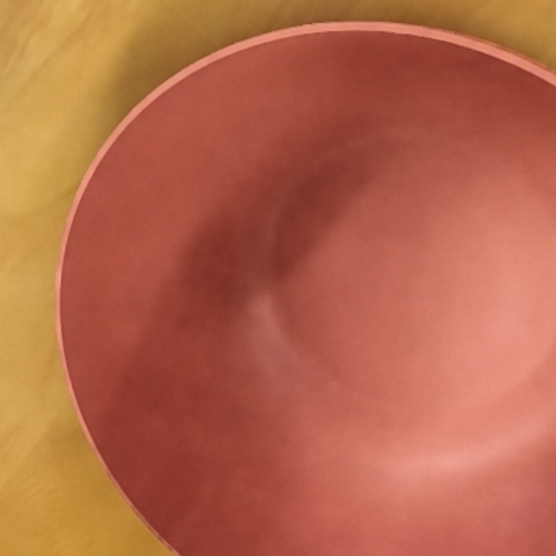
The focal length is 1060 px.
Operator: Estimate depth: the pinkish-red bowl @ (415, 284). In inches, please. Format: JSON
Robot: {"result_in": 12.3}
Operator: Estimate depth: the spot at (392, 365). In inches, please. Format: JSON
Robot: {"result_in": 12.8}
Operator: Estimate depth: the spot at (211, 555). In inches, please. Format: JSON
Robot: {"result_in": 12.0}
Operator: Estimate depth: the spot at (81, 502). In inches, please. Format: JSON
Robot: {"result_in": 15.5}
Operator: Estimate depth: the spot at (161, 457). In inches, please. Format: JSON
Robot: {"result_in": 12.3}
